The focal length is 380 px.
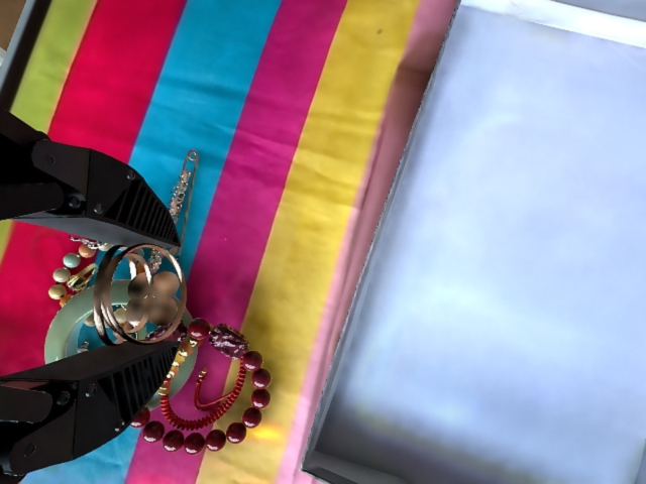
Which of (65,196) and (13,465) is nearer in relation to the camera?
(13,465)

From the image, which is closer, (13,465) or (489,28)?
(13,465)

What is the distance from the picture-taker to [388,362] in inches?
8.97

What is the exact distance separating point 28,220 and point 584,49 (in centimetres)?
30.4

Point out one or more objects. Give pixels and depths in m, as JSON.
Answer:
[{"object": "red cord bracelet", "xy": [190, 342], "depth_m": 0.221}, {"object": "multicolour bead bracelet", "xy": [71, 257], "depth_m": 0.252}, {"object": "rose gold ring", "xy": [143, 307], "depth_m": 0.171}, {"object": "rose gold brooch", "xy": [184, 178], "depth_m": 0.250}, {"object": "dark red bead bracelet", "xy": [224, 344], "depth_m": 0.217}]

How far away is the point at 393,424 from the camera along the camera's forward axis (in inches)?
8.79

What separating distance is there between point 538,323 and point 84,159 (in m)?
0.236

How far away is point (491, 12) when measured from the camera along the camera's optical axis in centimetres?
24.7

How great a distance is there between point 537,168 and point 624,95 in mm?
69

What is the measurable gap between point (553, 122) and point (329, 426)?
9.06 inches

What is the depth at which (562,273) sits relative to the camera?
0.731ft

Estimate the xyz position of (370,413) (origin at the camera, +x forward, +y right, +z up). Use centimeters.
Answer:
(22.5, 2.8, -10.2)

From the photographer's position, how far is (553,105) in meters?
0.235

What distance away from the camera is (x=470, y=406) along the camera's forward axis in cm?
22.0

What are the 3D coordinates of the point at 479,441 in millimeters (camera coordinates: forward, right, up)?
(217, 90, -114)

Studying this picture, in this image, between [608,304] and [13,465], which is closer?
[13,465]

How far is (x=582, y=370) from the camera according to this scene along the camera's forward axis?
21.5 cm

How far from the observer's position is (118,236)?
149 millimetres
